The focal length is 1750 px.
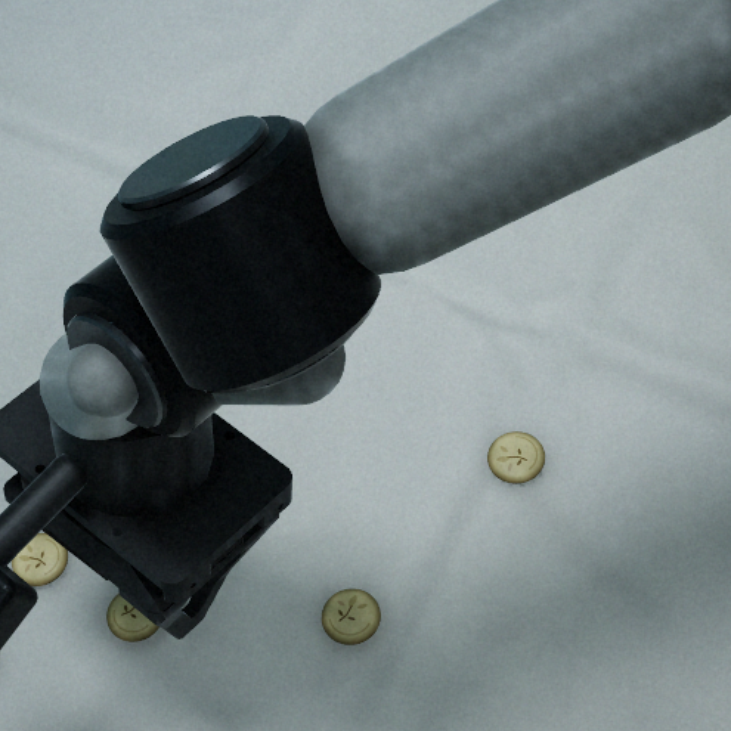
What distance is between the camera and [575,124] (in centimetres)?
47.3

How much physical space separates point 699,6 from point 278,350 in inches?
5.72

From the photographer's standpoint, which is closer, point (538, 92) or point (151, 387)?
point (538, 92)

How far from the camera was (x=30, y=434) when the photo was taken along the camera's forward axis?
639 mm

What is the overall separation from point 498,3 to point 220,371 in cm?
12.8

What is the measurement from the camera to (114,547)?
61.3 cm

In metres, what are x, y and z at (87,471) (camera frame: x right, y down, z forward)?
(-0.096, 0.037, 0.602)

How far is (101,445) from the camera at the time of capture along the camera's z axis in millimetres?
586

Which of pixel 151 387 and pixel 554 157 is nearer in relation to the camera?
pixel 554 157

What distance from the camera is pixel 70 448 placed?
598mm

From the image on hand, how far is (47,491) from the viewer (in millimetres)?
597

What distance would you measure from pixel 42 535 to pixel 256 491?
0.173 m

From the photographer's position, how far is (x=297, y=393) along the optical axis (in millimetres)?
501

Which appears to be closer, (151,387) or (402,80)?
(402,80)

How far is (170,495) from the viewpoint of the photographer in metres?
0.615

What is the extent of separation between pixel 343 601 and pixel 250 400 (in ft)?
0.761

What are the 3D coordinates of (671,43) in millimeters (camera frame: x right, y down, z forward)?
(82, -86, 469)
